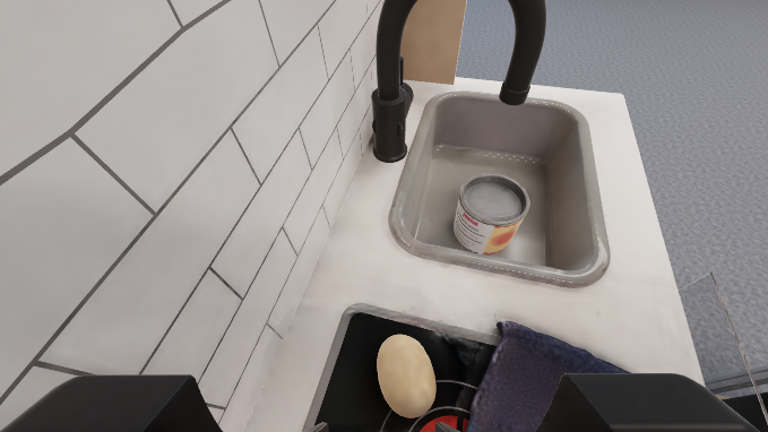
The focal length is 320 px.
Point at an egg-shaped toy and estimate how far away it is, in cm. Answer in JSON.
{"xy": [413, 371], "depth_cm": 17.7}
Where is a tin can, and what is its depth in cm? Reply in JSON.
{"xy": [492, 242], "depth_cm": 31.1}
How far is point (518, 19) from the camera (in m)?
0.213
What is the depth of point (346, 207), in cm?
29.3
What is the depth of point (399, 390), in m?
0.174
